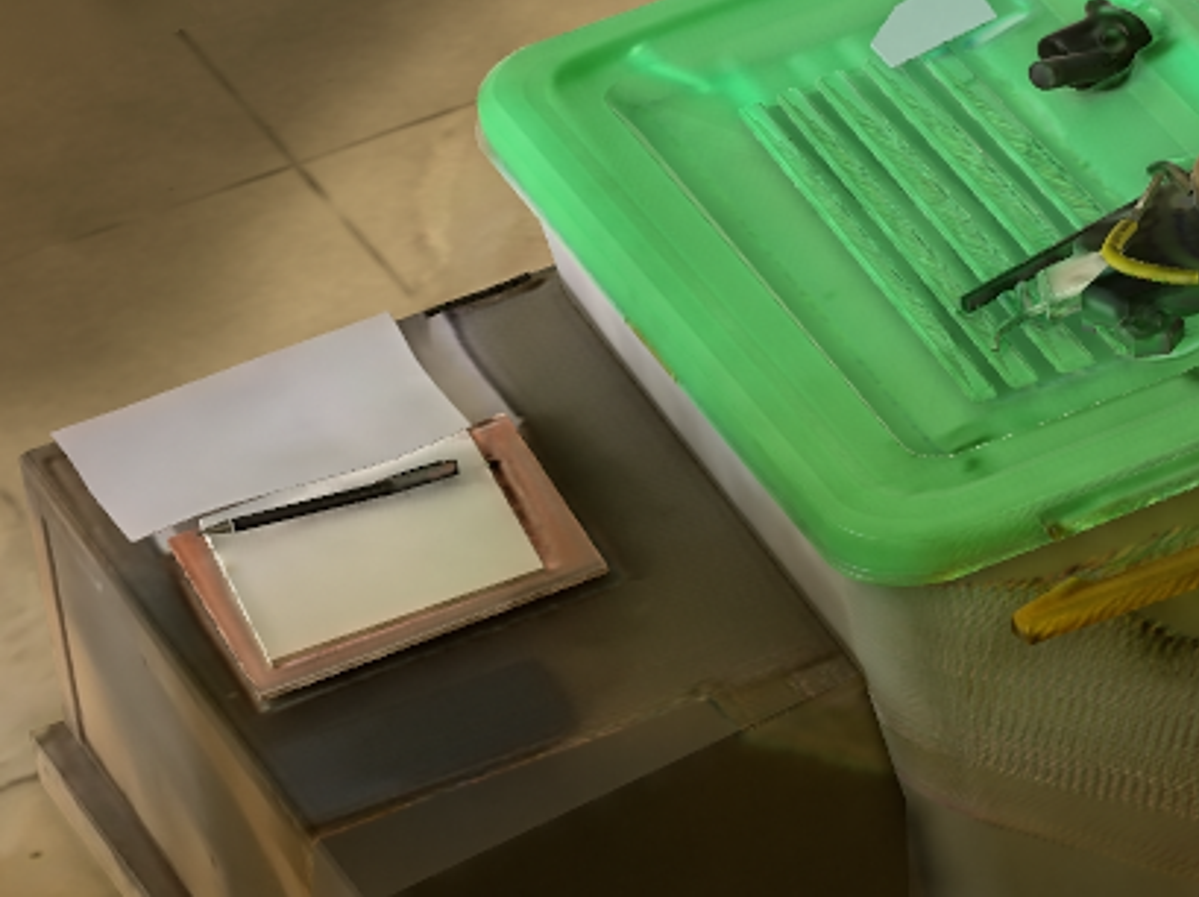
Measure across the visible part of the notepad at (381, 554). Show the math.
True size ≈ 20.2 cm
Opposite edges: (211, 618), (556, 489)
Size in the image = √((556 − 211)² + (618 − 489)²) = 368 px
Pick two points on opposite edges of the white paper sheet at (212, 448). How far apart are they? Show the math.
True size ≈ 20.1 cm
Opposite edges: (91, 492), (426, 372)
Size in the image = √((426 − 91)² + (492 − 372)²) = 356 px
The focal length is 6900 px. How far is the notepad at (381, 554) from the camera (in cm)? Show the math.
Distance = focal length × true size ÷ size in the image = 6900 × 20.2 ÷ 368 = 378.8 cm
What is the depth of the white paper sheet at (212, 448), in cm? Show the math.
Distance = focal length × true size ÷ size in the image = 6900 × 20.1 ÷ 356 = 389.6 cm
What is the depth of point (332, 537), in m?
3.717
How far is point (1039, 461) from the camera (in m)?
3.535
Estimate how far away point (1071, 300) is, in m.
3.650
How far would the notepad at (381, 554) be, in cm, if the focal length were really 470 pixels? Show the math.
Distance = focal length × true size ÷ size in the image = 470 × 20.2 ÷ 368 = 25.8 cm
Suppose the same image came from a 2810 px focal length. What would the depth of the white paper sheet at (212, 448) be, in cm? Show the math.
Distance = focal length × true size ÷ size in the image = 2810 × 20.1 ÷ 356 = 158.7 cm
